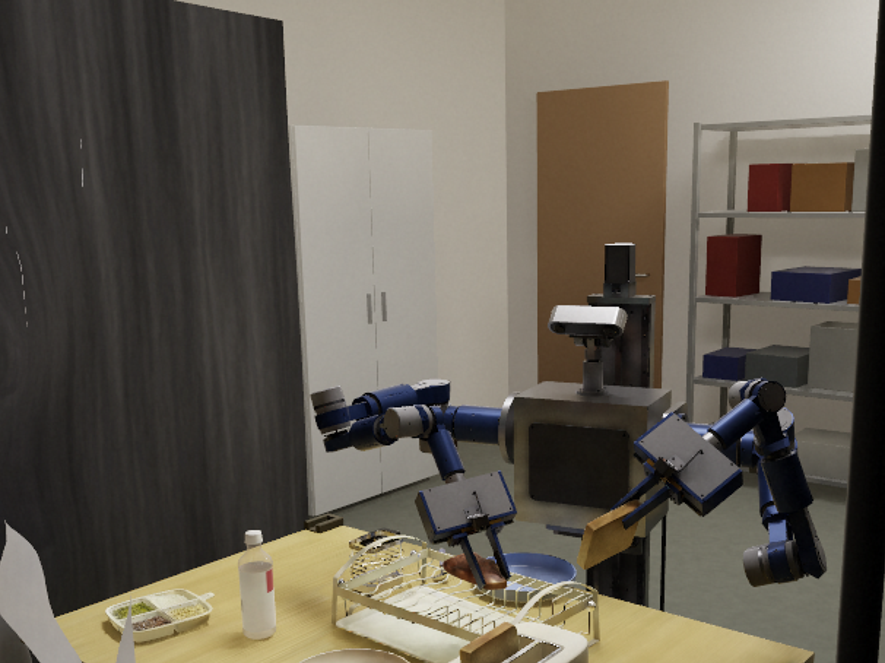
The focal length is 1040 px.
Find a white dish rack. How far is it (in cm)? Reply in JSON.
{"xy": [586, 598], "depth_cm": 184.3}
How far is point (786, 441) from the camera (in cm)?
167.8
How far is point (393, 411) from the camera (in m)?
1.794
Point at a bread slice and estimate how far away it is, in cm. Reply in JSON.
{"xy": [596, 533], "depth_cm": 156.1}
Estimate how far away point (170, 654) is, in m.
1.832
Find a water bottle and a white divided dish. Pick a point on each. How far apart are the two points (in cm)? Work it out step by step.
Water bottle: at (259, 589), depth ≈ 186.1 cm
White divided dish: at (154, 635), depth ≈ 189.0 cm
Gap across the image ≈ 21.7 cm
Depth gap = 189.0 - 186.1 = 2.9 cm
Straight-line distance = √(gap across the image² + depth gap²) = √(21.7² + 2.9²) = 21.9 cm
